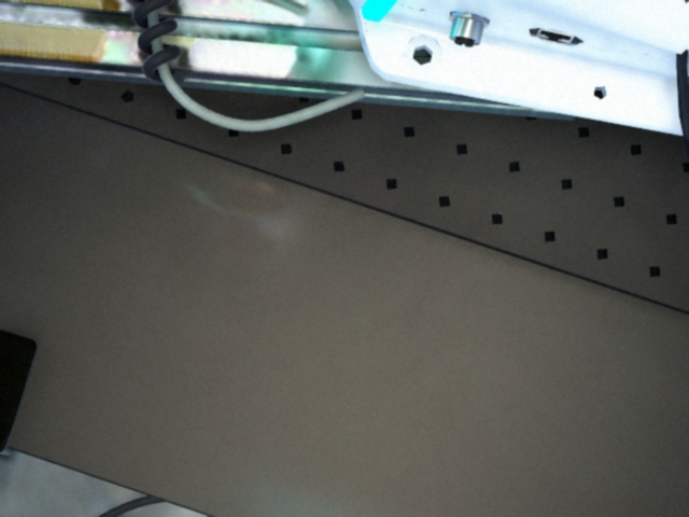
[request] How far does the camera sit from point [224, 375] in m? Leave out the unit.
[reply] 1.012
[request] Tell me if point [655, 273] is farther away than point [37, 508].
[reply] no
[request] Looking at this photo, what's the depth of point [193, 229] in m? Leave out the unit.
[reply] 1.019
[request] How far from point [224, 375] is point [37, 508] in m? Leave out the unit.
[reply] 0.789
